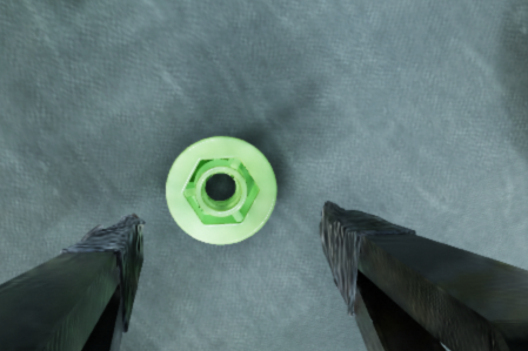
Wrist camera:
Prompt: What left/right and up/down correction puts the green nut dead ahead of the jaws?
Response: left 4 millimeters; down 14 millimeters

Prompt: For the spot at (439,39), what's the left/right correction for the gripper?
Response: right 68 millimeters

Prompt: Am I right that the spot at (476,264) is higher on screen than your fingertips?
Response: no

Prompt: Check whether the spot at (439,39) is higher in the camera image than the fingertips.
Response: yes

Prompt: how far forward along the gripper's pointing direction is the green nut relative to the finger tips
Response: 19 millimeters

